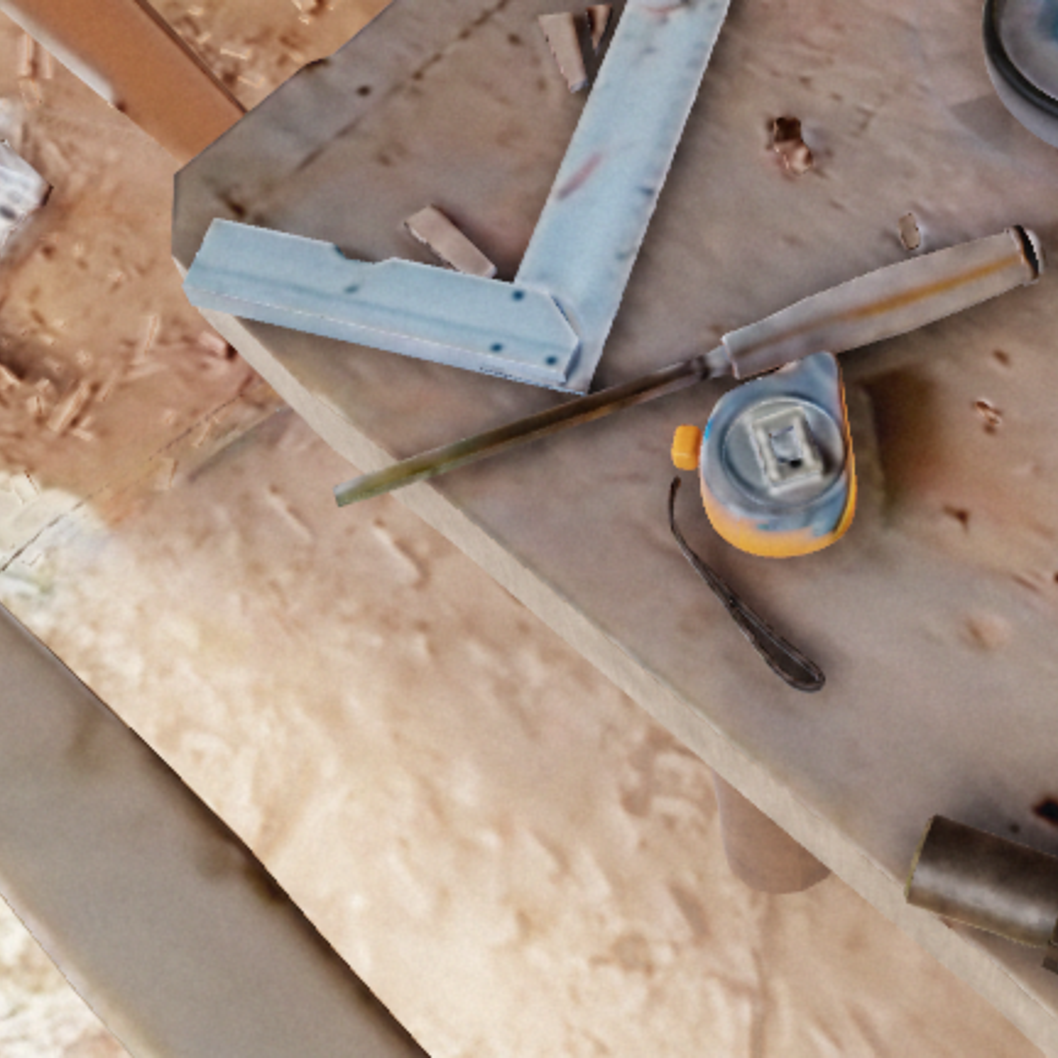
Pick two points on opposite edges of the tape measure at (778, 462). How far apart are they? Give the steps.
True size ≈ 6.1 cm
Endpoints: (743, 384), (818, 548)
Size in the image = √((818 - 743)² + (548 - 384)²) = 180 px
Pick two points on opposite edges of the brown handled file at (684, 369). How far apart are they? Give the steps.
True size ≈ 26.3 cm
Endpoints: (333, 486), (1043, 250)
Size in the image = √((1043 - 333)² + (486 - 250)²) = 748 px
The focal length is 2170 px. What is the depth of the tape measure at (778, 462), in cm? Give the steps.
Depth = focal length · true size / size in the image = 2170 · 6.1 / 180 = 73.5 cm
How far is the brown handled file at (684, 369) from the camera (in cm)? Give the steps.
Depth = focal length · true size / size in the image = 2170 · 26.3 / 748 = 76.3 cm
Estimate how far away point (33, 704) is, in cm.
61.7
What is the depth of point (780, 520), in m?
0.714
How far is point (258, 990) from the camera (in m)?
0.574
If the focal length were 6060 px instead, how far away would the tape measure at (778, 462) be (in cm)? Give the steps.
Depth = focal length · true size / size in the image = 6060 · 6.1 / 180 = 205.4 cm
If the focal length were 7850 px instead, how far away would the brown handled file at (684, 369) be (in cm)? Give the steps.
Depth = focal length · true size / size in the image = 7850 · 26.3 / 748 = 276.0 cm
